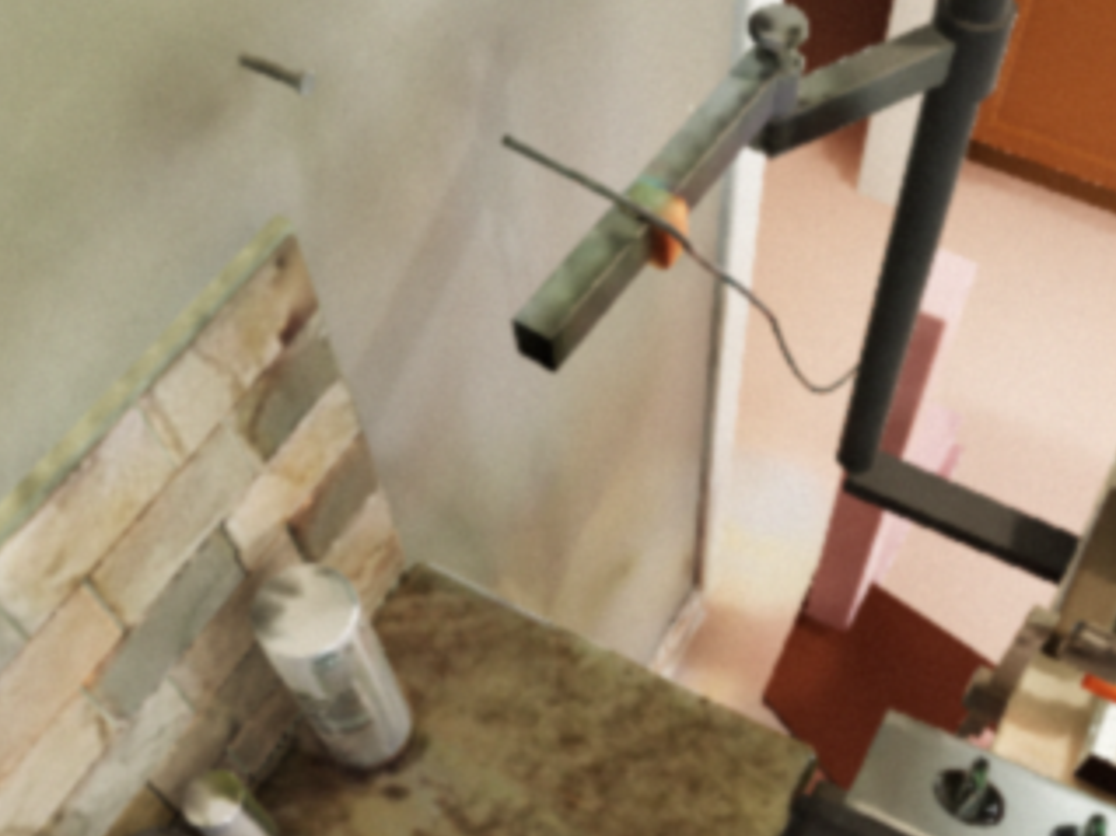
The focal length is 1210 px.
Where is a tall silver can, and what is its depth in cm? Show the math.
Pixel: (306, 606)
Edge pixels: (286, 688), (377, 642)
Apparent size = √((377 - 286)² + (688 - 642)²) = 102 px
Physical size ≈ 5.1 cm
Depth = focal length × physical size / apparent size = 1210 × 5.1 / 102 = 60.5 cm
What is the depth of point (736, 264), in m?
1.197
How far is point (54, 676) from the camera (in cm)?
51.6
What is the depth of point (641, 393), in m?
1.146
